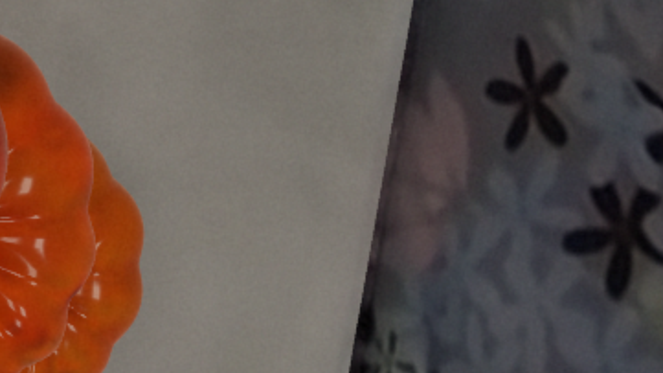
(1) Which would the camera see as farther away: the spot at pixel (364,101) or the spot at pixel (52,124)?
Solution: the spot at pixel (364,101)
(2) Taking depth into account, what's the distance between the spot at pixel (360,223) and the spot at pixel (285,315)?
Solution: 49mm
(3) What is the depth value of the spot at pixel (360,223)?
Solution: 385mm
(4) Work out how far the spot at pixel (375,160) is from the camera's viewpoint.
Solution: 389mm
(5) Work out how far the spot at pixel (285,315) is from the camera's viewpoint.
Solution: 364mm
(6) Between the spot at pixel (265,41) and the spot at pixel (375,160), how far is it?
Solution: 69mm
